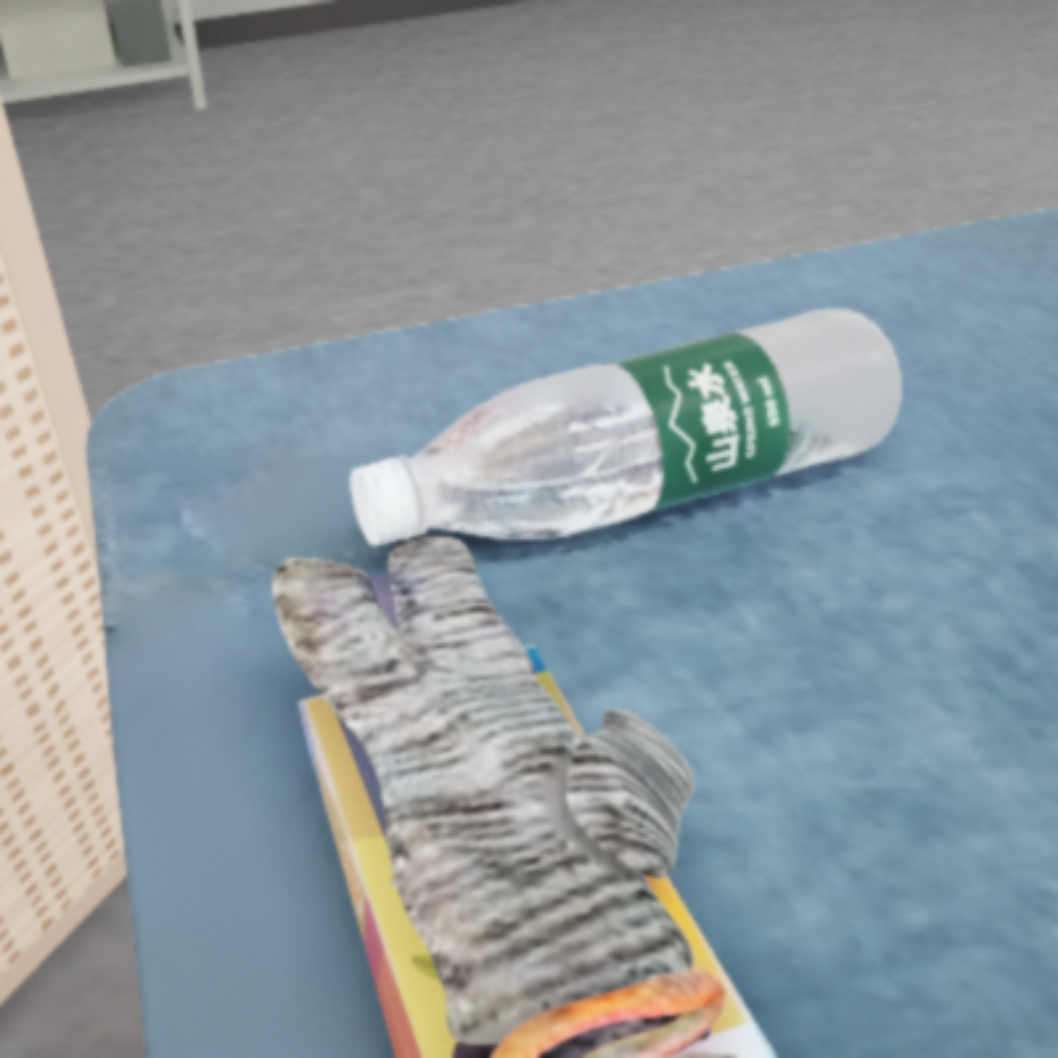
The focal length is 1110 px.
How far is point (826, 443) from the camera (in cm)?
45.7
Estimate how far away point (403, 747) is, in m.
0.306
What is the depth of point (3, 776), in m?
0.954
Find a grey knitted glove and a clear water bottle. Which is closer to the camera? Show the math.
Grey knitted glove: pixel (477, 733), depth ≈ 30.5 cm
Clear water bottle: pixel (808, 395), depth ≈ 44.4 cm
Depths: 30.5 < 44.4
Closer: grey knitted glove
